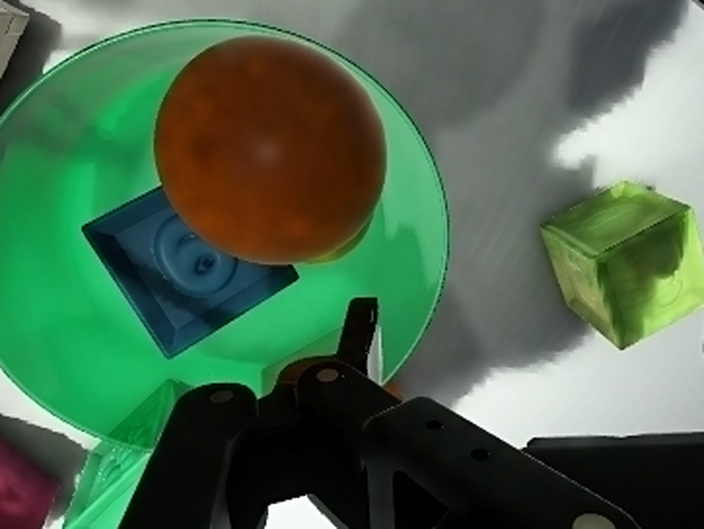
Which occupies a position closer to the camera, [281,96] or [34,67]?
[281,96]

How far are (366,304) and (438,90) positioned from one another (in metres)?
0.161

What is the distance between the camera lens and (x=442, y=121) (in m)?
0.283

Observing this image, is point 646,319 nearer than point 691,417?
Yes

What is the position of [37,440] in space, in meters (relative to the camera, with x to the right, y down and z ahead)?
(-0.148, 0.083, 0.308)

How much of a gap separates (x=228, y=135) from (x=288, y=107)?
0.66 inches

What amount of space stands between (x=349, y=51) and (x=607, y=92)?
0.439 ft

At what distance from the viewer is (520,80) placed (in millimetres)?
282

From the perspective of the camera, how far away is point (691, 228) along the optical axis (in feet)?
0.868

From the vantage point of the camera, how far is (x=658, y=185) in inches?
12.39

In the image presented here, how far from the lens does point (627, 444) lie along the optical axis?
9.3 cm

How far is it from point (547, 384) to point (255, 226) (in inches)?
9.60

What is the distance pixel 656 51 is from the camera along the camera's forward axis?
287mm

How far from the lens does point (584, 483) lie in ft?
0.281

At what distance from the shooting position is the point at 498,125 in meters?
0.288

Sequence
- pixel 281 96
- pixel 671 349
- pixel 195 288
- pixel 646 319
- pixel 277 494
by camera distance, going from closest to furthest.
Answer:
pixel 277 494, pixel 281 96, pixel 195 288, pixel 646 319, pixel 671 349

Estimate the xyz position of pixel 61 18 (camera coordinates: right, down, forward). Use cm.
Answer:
(-11.5, -9.8, 24.4)

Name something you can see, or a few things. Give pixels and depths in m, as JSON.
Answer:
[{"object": "toy orange", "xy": [247, 187], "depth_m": 0.159}, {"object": "light green block", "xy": [636, 277], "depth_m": 0.272}]
